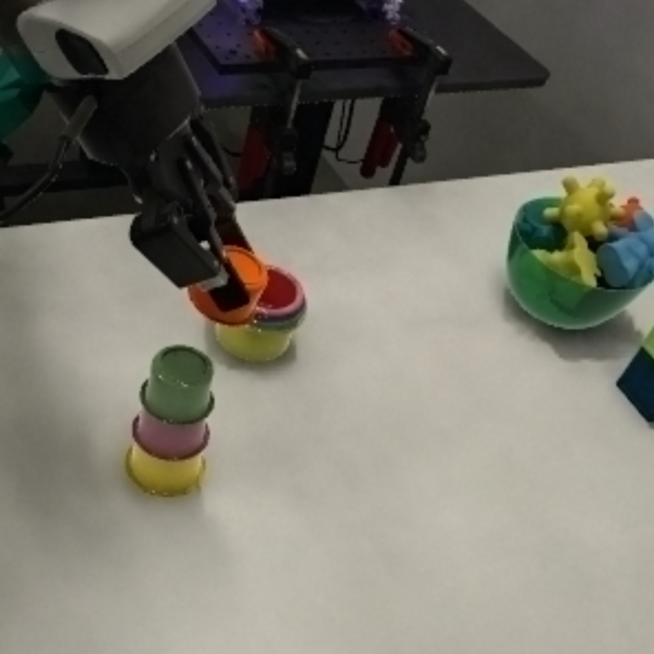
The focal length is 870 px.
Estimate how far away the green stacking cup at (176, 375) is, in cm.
63.1
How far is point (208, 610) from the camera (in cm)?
61.6
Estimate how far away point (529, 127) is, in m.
1.59
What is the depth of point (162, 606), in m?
0.61
